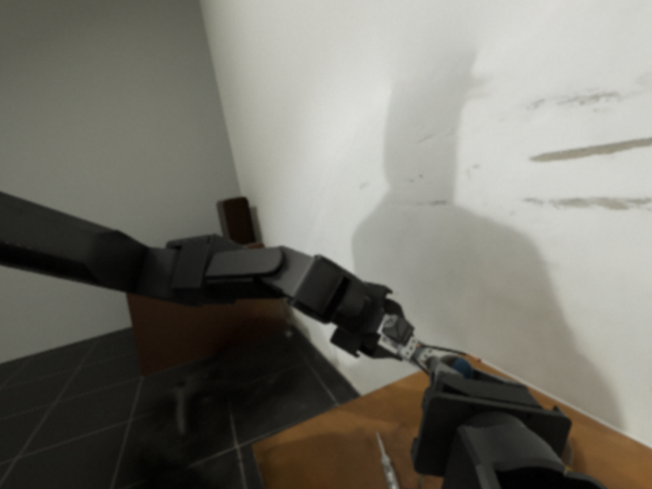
Seen from the camera, pixel (175, 280) lies at a depth of 559 mm.
From where the picture was taken, pixel (649, 486) is about 382 mm away.
The real-world distance between pixel (649, 486) and pixel (485, 397) is approximately 307 mm.
